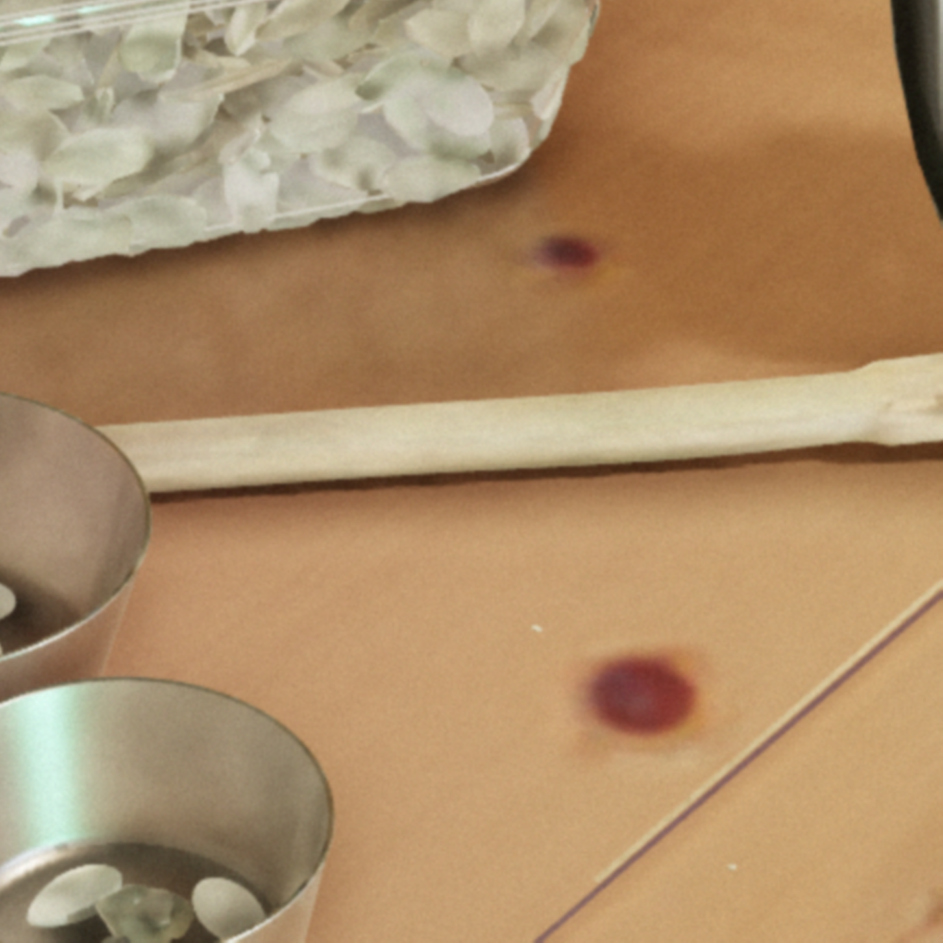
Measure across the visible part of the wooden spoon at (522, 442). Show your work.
Actual span ≈ 1.1 cm
Edge pixels: (519, 398), (525, 467)
Span in the image = sqrt((525 - 519)^2 + (467 - 398)^2) = 69 px
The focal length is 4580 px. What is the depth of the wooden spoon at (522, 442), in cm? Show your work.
Distance = focal length * actual span / span in the image = 4580 * 1.1 / 69 = 73.0 cm
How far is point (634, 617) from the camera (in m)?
0.723
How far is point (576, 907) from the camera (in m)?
0.668
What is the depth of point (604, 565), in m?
0.733
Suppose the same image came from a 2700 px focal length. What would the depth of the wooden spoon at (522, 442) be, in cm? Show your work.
Distance = focal length * actual span / span in the image = 2700 * 1.1 / 69 = 43.0 cm
